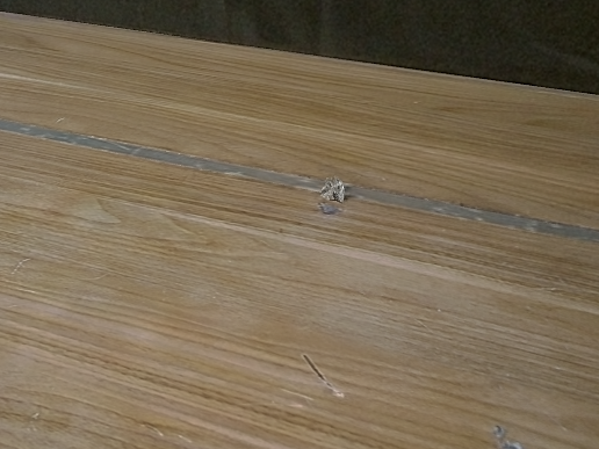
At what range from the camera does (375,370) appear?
1.355 ft

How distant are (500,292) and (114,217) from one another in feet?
0.91

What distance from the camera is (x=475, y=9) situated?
0.75 m

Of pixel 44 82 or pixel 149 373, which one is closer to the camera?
pixel 149 373

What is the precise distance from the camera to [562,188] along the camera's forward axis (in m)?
0.59

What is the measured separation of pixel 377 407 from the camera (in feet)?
1.28

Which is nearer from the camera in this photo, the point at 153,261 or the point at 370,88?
the point at 153,261

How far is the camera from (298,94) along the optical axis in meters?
0.72

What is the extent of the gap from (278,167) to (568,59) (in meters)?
0.34

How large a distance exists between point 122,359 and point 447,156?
342 millimetres

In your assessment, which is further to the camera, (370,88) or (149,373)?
(370,88)

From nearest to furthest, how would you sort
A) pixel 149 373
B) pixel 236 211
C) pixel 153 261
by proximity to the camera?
pixel 149 373, pixel 153 261, pixel 236 211

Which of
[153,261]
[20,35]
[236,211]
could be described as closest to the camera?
[153,261]

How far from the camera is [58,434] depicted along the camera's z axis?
363 mm

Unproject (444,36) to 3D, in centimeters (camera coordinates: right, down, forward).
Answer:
(14.7, -19.3, 76.9)

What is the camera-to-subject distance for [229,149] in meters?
0.62

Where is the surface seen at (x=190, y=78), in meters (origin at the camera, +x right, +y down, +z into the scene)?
(-0.114, -0.152, 0.750)

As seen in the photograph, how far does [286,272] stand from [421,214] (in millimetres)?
126

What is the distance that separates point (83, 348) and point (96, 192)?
0.18m

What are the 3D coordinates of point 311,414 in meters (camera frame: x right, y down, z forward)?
(0.006, 0.102, 0.383)

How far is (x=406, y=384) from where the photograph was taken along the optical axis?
0.41m

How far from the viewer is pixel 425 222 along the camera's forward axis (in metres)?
0.54

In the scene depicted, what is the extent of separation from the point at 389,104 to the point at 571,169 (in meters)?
0.18
